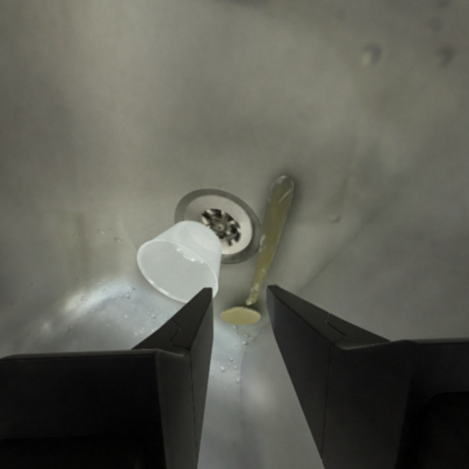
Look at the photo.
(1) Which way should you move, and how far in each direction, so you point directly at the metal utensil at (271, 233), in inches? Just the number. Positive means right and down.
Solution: [+1, -1]
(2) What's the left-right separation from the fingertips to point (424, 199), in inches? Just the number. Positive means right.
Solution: +4
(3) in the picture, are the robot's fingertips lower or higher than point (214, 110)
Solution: Lower.
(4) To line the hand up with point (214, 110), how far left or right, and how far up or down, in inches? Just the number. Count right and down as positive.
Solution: [+0, -4]
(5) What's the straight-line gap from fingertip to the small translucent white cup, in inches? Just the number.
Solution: 3
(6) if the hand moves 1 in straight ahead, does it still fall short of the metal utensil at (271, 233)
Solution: Yes.
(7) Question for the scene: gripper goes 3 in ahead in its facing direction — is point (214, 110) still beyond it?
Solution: No.
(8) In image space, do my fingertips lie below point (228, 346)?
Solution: No.
